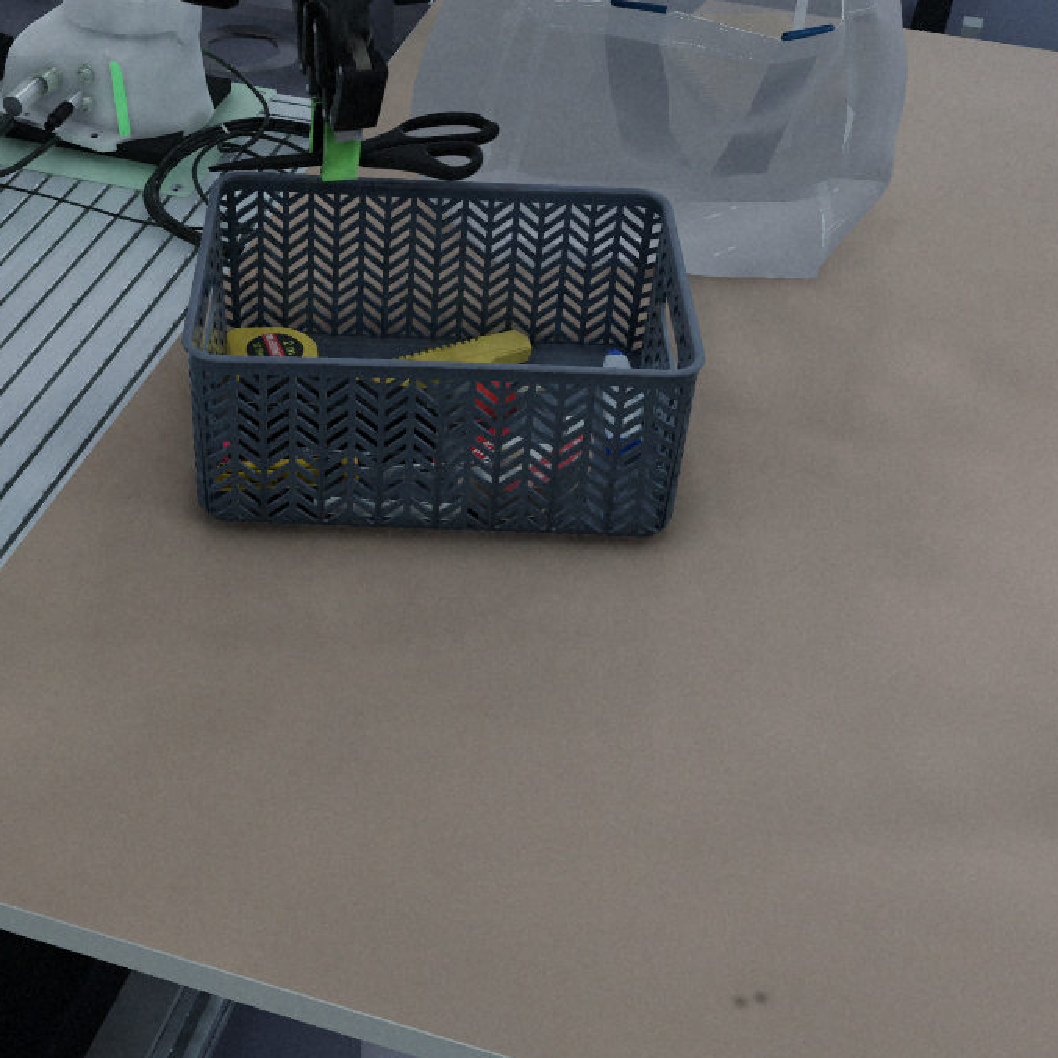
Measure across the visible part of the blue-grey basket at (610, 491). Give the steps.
Physical size ~ 30.7 cm
Edge pixels: (182, 344), (702, 364)
Size in the image = sqrt((702 - 182)**2 + (364 - 344)**2) = 520 px
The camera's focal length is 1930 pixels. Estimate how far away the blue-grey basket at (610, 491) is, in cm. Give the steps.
Distance = focal length * physical size / size in the image = 1930 * 30.7 / 520 = 113.9 cm
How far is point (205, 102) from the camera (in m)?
1.86
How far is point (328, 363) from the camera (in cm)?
108.4
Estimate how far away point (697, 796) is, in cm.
98.2
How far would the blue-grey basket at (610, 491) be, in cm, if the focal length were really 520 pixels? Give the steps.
Distance = focal length * physical size / size in the image = 520 * 30.7 / 520 = 30.7 cm
